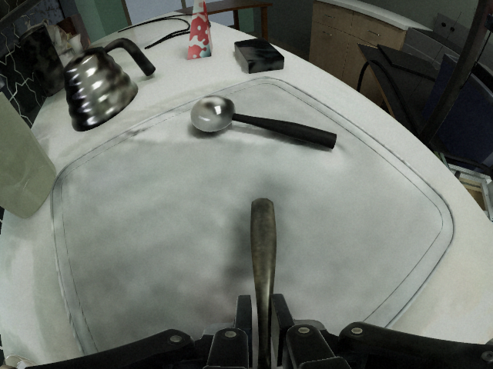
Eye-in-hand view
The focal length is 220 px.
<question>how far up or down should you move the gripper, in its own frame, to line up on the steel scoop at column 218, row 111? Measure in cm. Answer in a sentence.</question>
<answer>Move 16 centimeters up.</answer>
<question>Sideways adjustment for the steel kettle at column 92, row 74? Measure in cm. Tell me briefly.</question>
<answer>Around 25 centimeters left.</answer>
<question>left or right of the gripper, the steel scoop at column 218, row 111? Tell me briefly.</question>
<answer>left</answer>
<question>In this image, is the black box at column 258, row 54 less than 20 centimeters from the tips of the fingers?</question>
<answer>No.</answer>
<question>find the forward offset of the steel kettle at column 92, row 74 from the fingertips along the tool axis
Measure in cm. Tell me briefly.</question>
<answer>13 centimeters.</answer>
